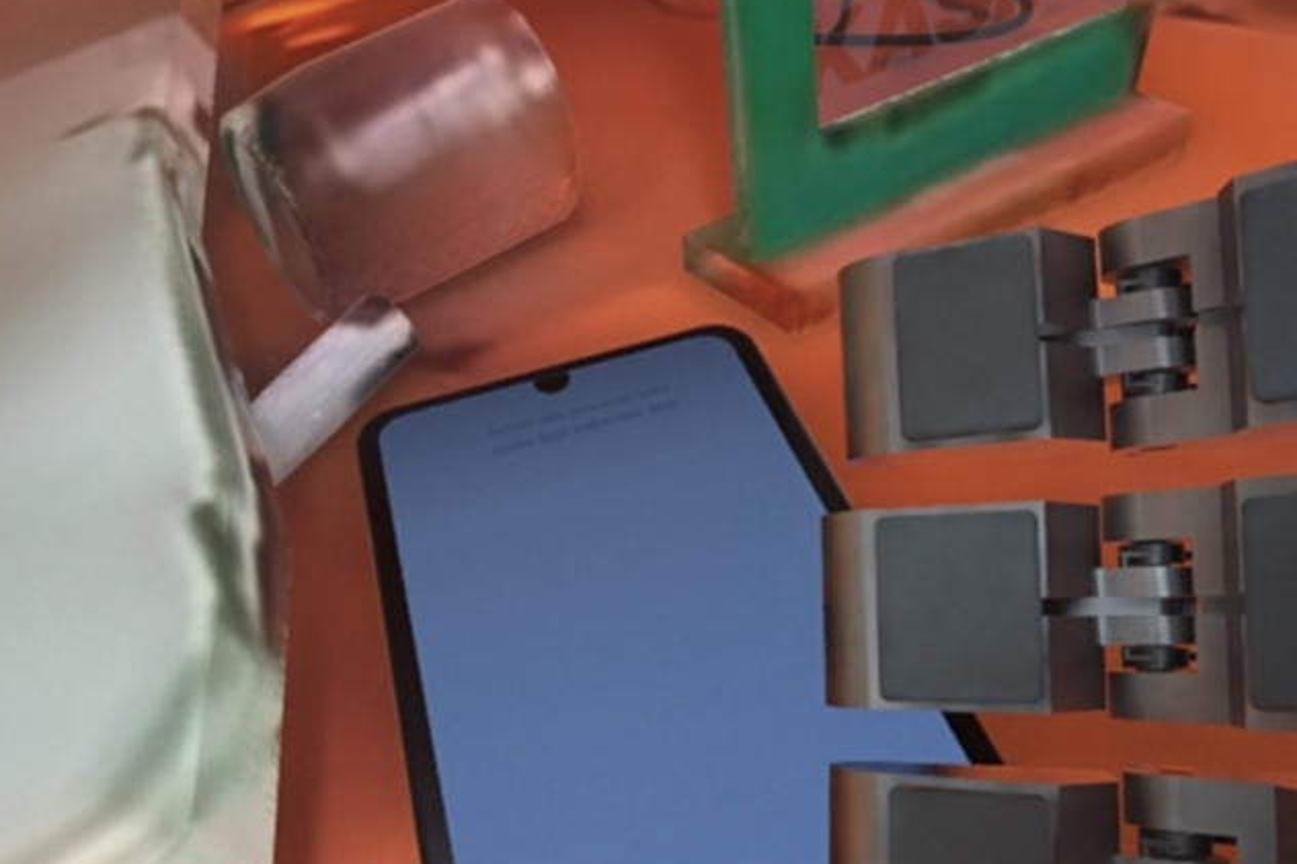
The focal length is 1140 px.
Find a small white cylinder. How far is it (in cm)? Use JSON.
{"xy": [325, 370], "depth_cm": 22.9}
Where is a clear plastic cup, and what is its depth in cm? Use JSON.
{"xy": [405, 169], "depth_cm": 23.2}
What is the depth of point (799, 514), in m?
0.190
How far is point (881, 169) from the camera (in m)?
0.241
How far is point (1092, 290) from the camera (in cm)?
13.3
